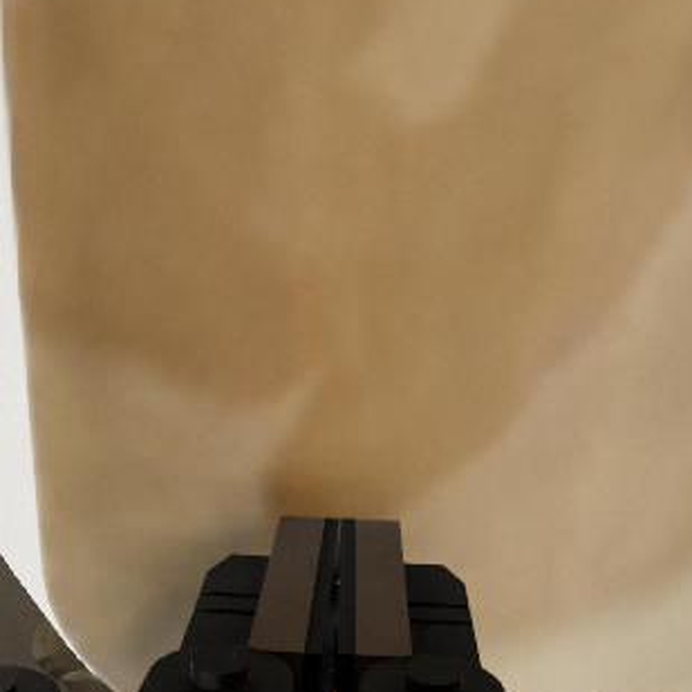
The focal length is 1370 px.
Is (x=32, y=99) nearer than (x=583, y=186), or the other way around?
(x=32, y=99)

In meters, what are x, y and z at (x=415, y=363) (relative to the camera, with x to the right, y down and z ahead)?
(0.008, 0.002, 0.164)

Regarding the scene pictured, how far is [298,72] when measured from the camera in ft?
0.437

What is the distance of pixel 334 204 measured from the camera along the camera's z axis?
0.472 feet

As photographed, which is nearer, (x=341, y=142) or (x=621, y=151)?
(x=341, y=142)

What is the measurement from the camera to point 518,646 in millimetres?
207

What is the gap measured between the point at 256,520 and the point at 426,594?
2.4 cm

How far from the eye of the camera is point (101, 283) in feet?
0.426

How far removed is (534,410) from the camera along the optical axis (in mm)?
183

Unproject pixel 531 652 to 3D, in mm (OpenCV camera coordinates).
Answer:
(28, 46, 210)

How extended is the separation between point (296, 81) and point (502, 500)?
0.251 ft

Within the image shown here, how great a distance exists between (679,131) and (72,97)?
0.088 m

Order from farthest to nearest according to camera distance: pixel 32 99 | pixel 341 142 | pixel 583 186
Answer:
1. pixel 583 186
2. pixel 341 142
3. pixel 32 99

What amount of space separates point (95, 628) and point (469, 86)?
71 millimetres

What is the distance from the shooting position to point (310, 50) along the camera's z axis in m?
0.133

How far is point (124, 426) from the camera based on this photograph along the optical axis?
140mm

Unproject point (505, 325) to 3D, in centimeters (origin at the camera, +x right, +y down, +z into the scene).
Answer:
(2.0, -0.3, 17.1)

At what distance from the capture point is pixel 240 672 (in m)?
0.113

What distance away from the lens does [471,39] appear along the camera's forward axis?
0.145 meters

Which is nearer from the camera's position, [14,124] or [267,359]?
[14,124]

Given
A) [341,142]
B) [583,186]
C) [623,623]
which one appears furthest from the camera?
[623,623]

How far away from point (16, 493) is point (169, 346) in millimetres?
22
